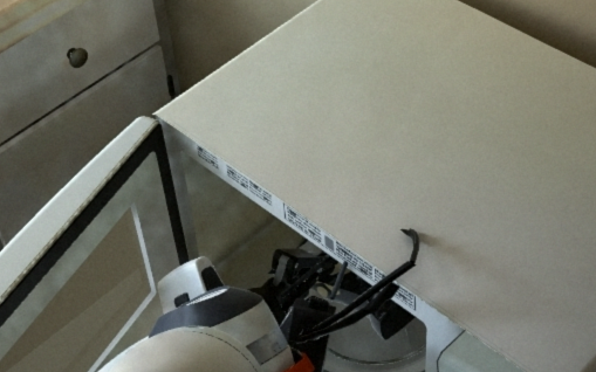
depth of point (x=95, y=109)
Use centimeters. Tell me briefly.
Approximately 180 centimeters.
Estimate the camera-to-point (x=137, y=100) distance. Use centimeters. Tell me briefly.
It's roughly 186 centimeters from the lens.
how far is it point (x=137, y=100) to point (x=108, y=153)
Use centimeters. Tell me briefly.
76 centimeters or so.
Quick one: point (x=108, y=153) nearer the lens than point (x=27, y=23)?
yes
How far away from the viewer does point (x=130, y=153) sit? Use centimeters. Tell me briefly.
112 centimeters or so.
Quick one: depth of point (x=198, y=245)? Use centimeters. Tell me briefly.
About 129 centimeters from the camera.
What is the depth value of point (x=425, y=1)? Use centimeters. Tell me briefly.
That's 126 centimeters.
